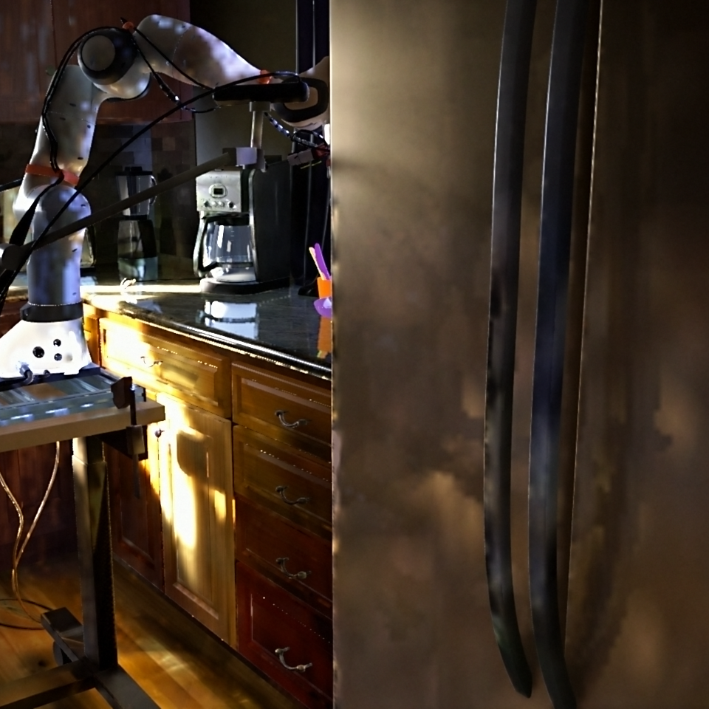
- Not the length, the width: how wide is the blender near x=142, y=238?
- 0.14m
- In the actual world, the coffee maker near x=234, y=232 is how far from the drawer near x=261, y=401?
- 0.72m or so.
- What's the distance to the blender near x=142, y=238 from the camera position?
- 3.39m or so.
